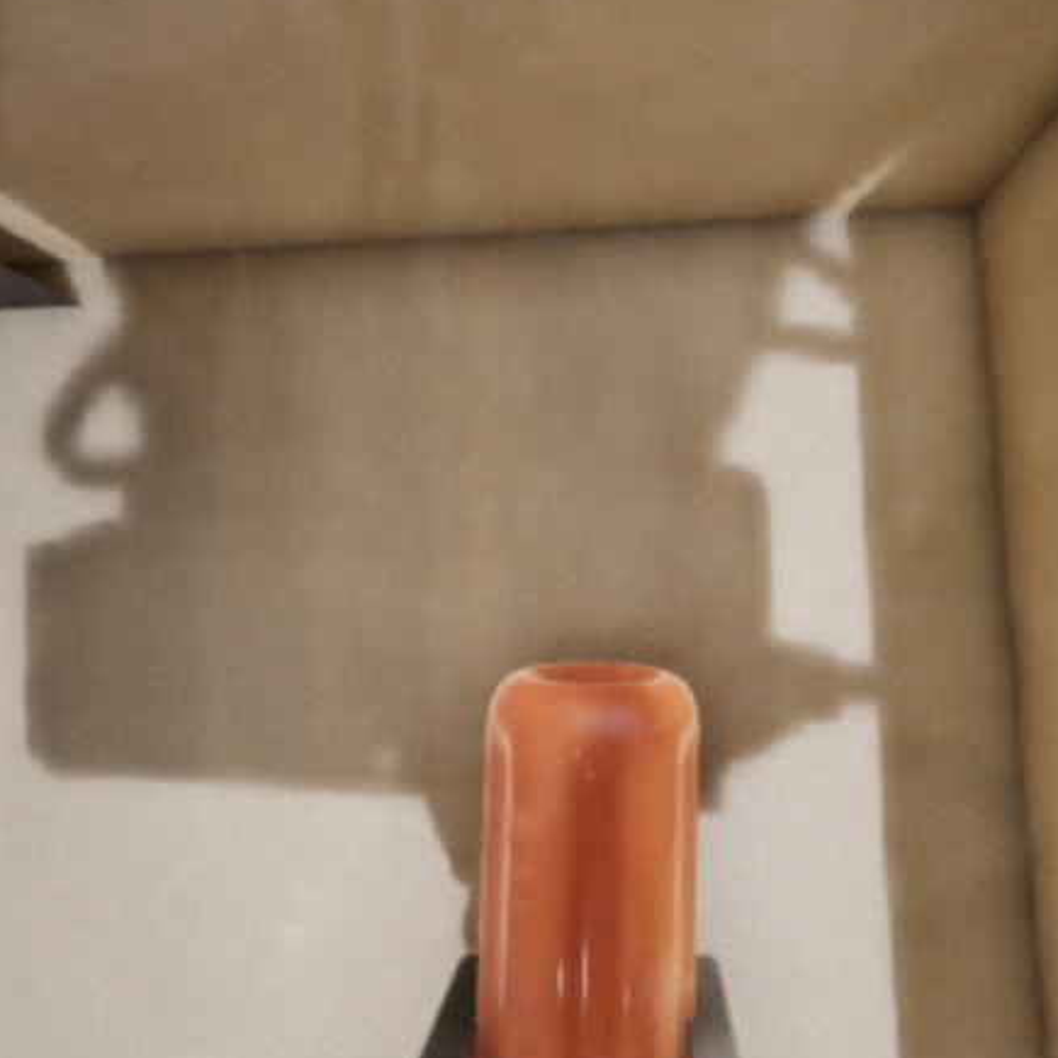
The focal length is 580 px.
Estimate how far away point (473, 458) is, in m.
0.13
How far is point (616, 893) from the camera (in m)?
0.07
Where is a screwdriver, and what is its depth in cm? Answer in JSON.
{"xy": [599, 915], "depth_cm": 7.0}
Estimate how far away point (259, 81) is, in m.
0.09
